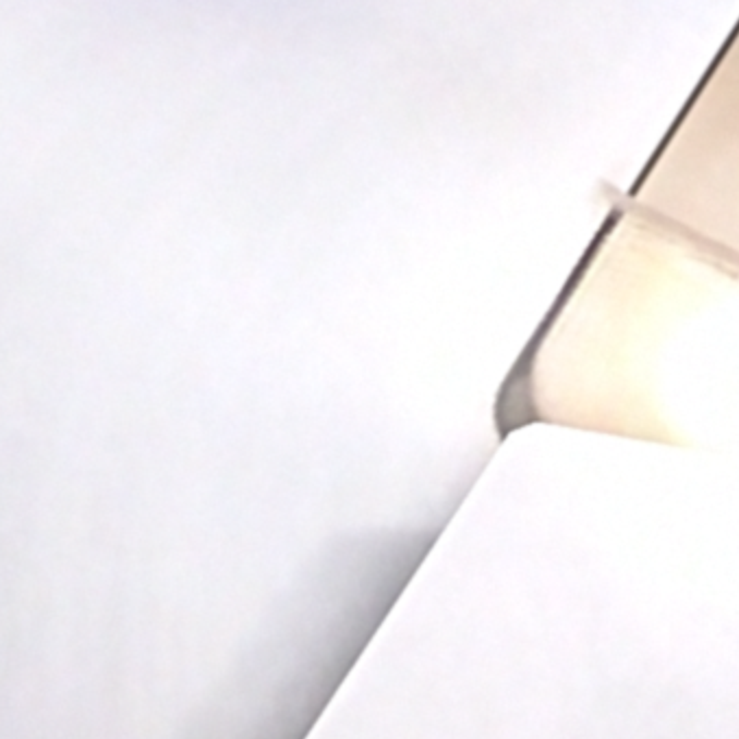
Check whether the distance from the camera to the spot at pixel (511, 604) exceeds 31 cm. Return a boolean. False
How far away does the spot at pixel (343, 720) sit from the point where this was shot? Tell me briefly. Around 12.9 cm.
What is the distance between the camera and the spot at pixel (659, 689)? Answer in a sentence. The camera is 12.3 cm from the spot at pixel (659, 689).
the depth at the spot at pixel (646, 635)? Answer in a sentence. The spot at pixel (646, 635) sits about 12.6 cm away.
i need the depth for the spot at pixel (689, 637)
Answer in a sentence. The spot at pixel (689, 637) sits about 12.5 cm away.
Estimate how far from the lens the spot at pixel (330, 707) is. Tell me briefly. 13.0 cm, roughly.
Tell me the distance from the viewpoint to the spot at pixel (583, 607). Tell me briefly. Maybe 12.9 cm.
